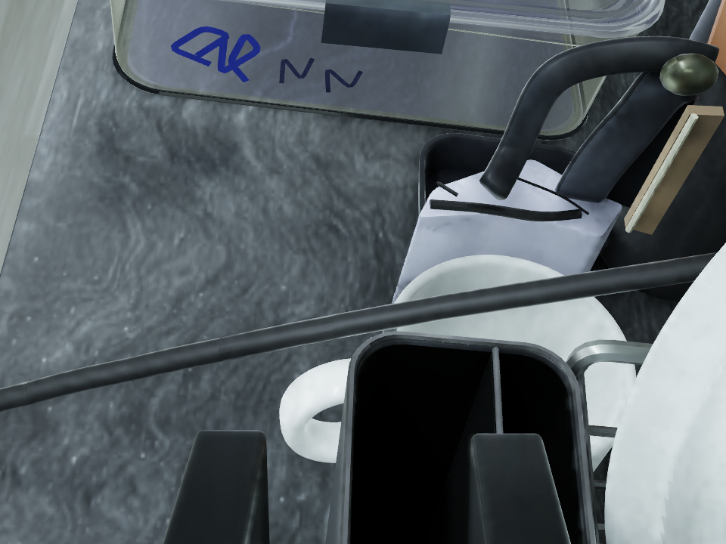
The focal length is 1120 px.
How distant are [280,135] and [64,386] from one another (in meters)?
0.193

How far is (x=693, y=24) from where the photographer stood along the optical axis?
25.20 inches

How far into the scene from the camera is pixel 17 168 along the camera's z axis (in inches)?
63.53

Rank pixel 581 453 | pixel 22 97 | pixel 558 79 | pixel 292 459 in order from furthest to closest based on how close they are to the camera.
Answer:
pixel 22 97 → pixel 292 459 → pixel 558 79 → pixel 581 453

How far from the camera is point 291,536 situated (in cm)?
41.2

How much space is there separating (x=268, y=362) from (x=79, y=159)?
13.5cm

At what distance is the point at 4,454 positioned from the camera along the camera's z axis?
1.360ft

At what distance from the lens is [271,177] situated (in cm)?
51.8

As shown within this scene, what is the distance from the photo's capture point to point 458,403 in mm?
298

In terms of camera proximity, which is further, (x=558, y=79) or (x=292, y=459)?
(x=292, y=459)

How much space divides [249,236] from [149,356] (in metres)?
0.125

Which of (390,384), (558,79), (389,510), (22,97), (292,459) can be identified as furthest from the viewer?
(22,97)

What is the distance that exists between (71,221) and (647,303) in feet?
0.850

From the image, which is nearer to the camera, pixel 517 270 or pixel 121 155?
pixel 517 270

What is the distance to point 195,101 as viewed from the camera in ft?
1.772

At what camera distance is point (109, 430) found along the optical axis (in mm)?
427

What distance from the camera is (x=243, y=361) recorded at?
45.5 cm

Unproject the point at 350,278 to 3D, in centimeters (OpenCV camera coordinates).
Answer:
(-0.5, 0.3, 48.9)

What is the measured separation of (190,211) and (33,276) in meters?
0.074

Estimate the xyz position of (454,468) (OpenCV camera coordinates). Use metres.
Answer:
(0.026, 0.056, 0.316)

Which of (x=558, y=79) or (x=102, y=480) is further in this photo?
(x=102, y=480)

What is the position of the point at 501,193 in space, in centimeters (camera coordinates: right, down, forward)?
(4.9, -2.8, 39.4)

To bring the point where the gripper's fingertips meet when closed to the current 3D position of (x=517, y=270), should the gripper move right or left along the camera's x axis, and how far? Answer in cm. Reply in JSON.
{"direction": "right", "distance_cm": 5.4}

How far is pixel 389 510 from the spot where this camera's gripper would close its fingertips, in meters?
0.232

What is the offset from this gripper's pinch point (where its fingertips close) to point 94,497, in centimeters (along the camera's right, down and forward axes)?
(-9.9, 5.7, 29.2)

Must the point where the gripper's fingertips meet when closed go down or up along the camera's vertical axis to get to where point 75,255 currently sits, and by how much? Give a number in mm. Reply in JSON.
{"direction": "up", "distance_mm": 32}
